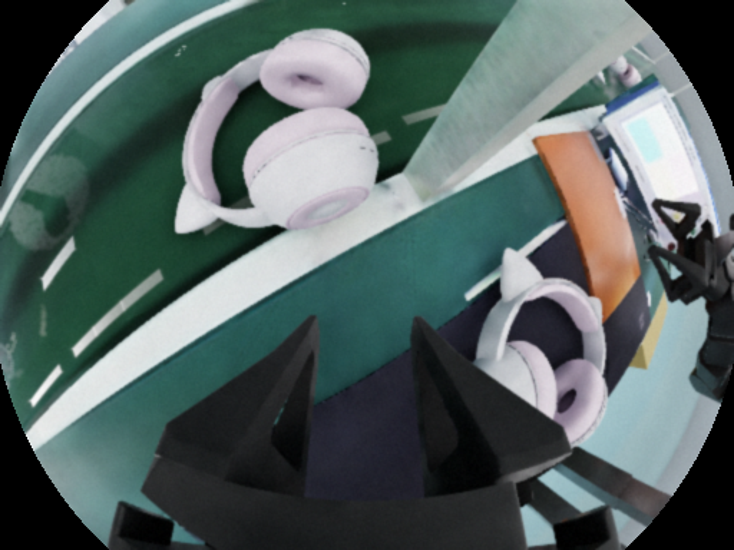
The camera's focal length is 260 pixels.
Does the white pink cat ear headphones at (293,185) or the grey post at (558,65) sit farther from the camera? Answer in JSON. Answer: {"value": "white pink cat ear headphones"}
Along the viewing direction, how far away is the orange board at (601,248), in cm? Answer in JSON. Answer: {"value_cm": 25.6}
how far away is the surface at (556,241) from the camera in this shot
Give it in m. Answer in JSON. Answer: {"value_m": 0.252}
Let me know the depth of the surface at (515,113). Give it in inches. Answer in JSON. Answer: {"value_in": 3.6}
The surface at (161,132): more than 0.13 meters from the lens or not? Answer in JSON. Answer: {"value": true}
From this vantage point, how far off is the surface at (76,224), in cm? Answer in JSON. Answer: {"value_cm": 17.7}
